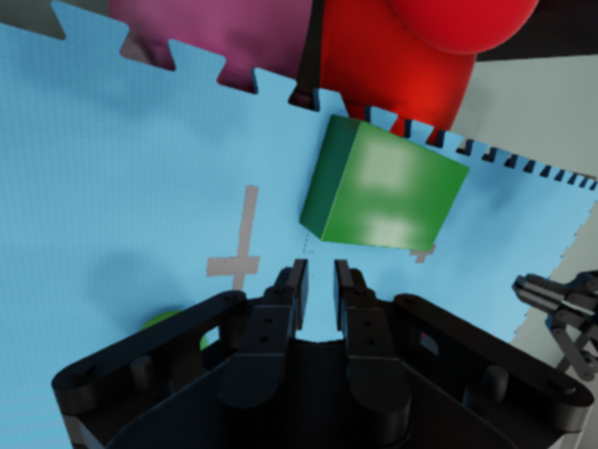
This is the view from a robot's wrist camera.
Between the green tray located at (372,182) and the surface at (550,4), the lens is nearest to the green tray located at (372,182).
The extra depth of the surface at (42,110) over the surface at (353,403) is 13 cm.
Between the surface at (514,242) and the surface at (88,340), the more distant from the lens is the surface at (514,242).
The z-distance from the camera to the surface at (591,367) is 25 cm.
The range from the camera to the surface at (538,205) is 49 cm.
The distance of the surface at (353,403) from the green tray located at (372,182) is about 22 cm.
